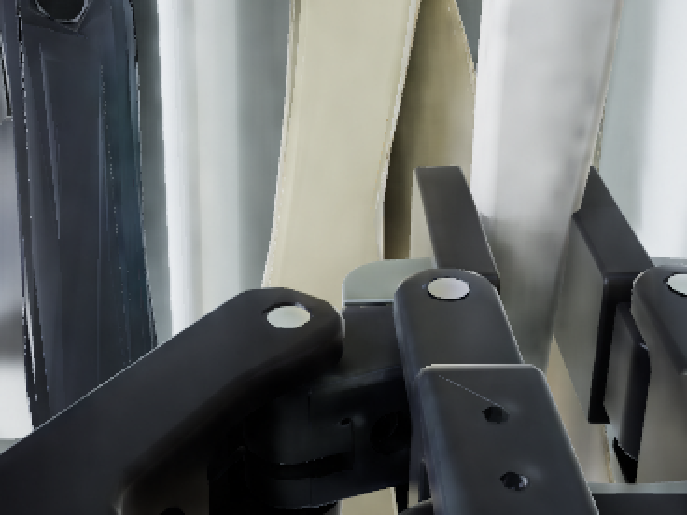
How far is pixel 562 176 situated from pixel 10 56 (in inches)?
4.30

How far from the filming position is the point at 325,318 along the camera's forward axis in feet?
0.39

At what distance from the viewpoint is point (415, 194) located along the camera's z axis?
0.536ft

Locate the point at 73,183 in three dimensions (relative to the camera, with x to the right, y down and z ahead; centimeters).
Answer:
(-5.1, -1.4, 20.8)

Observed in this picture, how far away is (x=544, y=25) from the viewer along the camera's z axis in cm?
13.9

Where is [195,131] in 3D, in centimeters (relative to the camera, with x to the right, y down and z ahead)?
(-2.6, -2.2, 19.0)

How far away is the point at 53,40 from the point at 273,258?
0.188 ft

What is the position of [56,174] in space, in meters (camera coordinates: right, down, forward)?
(-0.054, -0.016, 0.207)

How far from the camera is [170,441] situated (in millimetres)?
100

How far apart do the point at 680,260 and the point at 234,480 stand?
2.47 inches

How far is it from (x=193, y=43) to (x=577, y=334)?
80 millimetres

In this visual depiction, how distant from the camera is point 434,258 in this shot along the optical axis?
0.459ft

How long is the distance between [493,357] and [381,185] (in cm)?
8.8

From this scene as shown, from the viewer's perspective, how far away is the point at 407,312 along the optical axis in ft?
0.40

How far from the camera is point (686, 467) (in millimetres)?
109

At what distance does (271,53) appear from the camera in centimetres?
23.0

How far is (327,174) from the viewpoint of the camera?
196 millimetres
